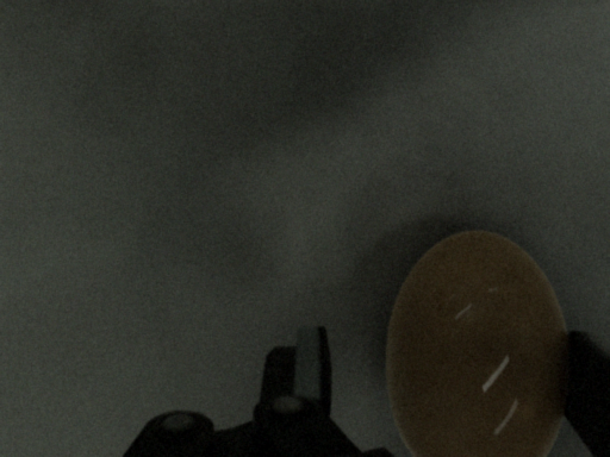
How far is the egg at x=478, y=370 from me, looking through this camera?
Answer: Its depth is about 146 mm.
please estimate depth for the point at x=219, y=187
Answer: The point at x=219, y=187 sits about 181 mm away.
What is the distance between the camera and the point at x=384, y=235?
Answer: 183 mm or so.
